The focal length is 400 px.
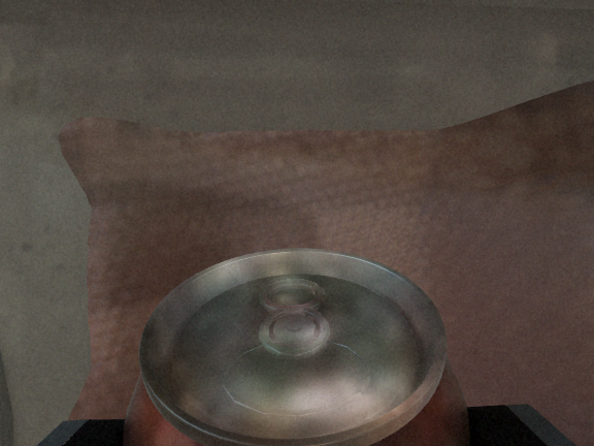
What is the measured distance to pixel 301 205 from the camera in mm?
400

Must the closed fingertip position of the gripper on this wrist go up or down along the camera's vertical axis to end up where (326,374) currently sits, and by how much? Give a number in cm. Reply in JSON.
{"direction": "up", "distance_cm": 2.2}

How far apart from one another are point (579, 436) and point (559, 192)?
15.7cm

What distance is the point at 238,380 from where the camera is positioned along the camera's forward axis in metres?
0.065

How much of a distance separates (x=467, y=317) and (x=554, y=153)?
0.506ft

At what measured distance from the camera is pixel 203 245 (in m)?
0.399

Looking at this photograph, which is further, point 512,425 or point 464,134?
point 464,134

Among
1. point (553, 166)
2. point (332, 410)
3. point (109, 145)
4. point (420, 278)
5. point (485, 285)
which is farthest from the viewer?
point (420, 278)

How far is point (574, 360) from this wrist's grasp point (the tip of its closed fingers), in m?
0.251

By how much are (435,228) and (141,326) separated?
28.2cm

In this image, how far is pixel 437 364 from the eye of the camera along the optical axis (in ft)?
0.198

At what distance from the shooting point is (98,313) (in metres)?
0.324

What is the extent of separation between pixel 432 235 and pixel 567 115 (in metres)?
0.163

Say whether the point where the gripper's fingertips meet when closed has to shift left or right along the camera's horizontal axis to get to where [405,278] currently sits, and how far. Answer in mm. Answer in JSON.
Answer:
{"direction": "right", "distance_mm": 23}

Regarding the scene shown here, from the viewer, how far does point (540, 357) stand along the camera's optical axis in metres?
0.277

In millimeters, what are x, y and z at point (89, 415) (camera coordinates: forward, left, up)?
(302, 156, -145)

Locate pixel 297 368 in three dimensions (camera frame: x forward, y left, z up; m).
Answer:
(0.066, 0.000, -0.024)

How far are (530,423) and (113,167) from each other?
0.316 metres

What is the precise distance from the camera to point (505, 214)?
0.305 meters

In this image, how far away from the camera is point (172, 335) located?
0.078 meters

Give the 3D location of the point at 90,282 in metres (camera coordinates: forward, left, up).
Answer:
(0.323, 0.166, -0.048)

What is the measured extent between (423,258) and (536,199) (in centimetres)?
12.9

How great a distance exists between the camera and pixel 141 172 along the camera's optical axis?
334 mm

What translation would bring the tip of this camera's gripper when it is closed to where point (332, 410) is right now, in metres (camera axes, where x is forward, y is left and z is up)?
(-0.027, -0.005, 0.019)

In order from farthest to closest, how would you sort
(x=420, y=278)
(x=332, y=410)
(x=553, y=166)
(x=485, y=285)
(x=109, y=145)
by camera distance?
(x=420, y=278) → (x=485, y=285) → (x=109, y=145) → (x=553, y=166) → (x=332, y=410)

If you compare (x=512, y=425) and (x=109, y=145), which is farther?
(x=109, y=145)

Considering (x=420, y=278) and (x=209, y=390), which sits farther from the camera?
(x=420, y=278)
